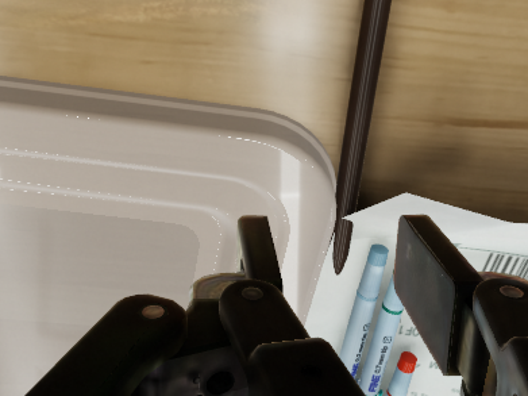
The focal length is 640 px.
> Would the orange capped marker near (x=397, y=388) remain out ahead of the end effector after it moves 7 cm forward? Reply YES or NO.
YES
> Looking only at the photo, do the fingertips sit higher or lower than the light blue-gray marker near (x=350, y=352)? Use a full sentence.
In the photo, the fingertips appear higher than the light blue-gray marker near (x=350, y=352).
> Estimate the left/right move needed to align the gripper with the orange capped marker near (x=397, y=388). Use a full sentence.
I need to move sideways to line up with the orange capped marker near (x=397, y=388), and the move is 7.2 cm to the right.
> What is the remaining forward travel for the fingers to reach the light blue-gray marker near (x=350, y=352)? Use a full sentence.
Depth-wise, along the approach, the light blue-gray marker near (x=350, y=352) lies in front of the fingers by 12.6 cm.
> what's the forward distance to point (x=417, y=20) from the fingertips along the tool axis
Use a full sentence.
Looking down the gripper's axis, the fingertips are behind point (x=417, y=20) by 10.6 cm.
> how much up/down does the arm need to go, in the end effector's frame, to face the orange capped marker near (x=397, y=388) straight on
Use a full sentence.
For the arm to point straight at the orange capped marker near (x=397, y=388), its up/down shift in the gripper's own frame is 14.6 cm down.
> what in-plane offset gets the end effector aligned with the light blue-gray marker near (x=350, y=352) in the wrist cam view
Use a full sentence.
Centering the claw on the light blue-gray marker near (x=350, y=352) means moving it 4.4 cm to the right and 12.0 cm down.
